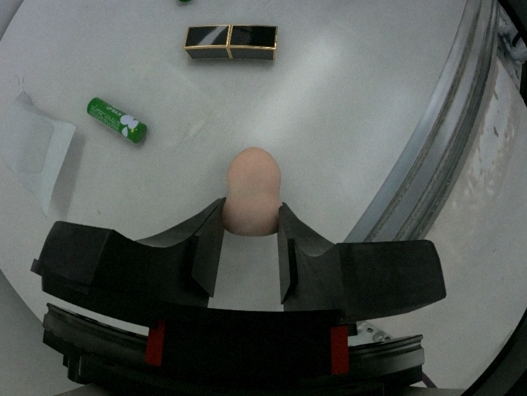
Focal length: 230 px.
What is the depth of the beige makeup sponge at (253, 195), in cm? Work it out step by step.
Real span ≈ 5.2 cm
Endpoints: (249, 236), (259, 147)
Apparent span = √((259 − 249)² + (236 − 147)²) = 90 px
Depth = focal length × real span ÷ apparent span = 230 × 5.2 ÷ 90 = 13.3 cm
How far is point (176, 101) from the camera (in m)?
0.174
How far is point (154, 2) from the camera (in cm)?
15.6
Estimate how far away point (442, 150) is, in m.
0.194
